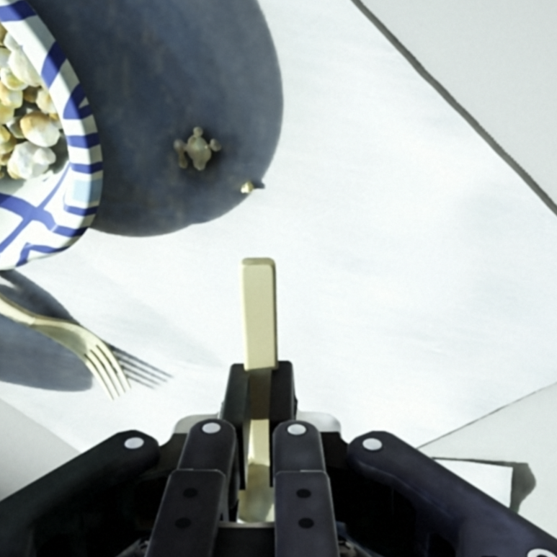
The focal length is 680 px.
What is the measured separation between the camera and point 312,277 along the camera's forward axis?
303 millimetres

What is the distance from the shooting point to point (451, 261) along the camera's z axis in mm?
279

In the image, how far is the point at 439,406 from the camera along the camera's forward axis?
1.108 feet

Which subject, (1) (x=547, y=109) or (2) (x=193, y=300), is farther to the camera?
(2) (x=193, y=300)

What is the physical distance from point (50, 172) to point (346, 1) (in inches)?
5.83

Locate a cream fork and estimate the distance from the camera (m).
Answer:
[88,341], 0.371 m

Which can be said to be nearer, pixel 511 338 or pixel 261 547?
pixel 261 547

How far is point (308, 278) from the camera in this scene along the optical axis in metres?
0.30

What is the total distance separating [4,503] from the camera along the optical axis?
0.14 m

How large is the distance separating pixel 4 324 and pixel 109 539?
0.823ft

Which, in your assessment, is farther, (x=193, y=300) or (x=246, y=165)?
(x=193, y=300)

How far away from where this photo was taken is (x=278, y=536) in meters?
0.13

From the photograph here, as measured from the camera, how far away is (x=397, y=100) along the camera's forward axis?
9.44 inches

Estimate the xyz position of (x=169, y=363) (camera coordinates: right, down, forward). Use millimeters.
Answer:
(-59, 46, 367)

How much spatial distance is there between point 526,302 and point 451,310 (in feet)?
0.10

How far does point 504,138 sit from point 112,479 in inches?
6.93

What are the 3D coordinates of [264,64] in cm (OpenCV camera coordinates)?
(-0.5, -7.6, 24.4)

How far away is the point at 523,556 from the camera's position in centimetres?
12.5
